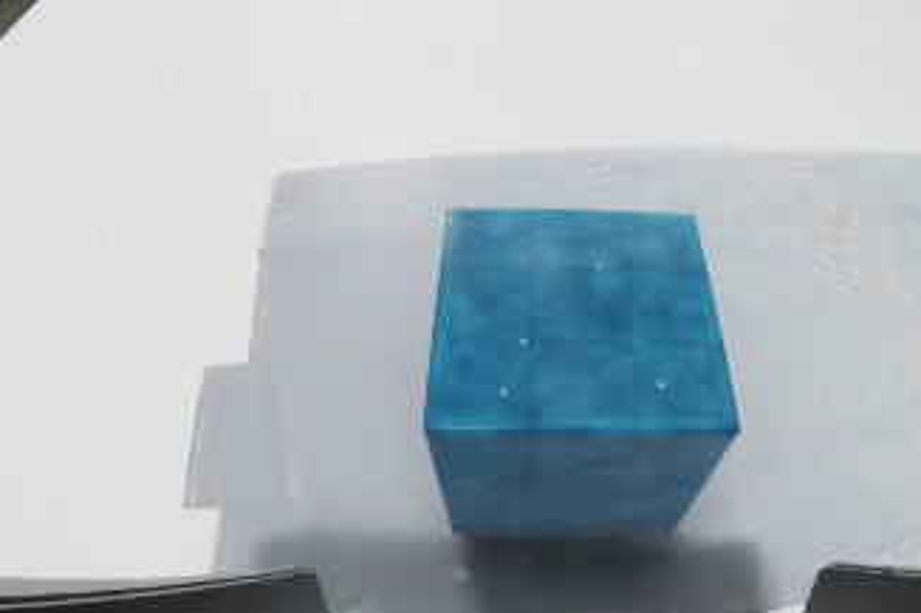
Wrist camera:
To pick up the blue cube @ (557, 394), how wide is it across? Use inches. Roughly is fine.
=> About 2in across.
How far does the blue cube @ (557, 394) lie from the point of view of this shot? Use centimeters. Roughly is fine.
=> I'd say 12cm.
